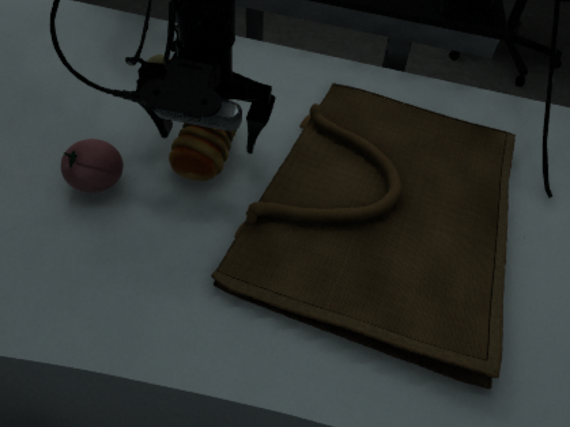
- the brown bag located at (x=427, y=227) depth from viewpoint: 51 cm
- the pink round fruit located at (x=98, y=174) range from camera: 51 cm
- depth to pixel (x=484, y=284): 46 cm
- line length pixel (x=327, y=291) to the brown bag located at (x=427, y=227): 15 cm
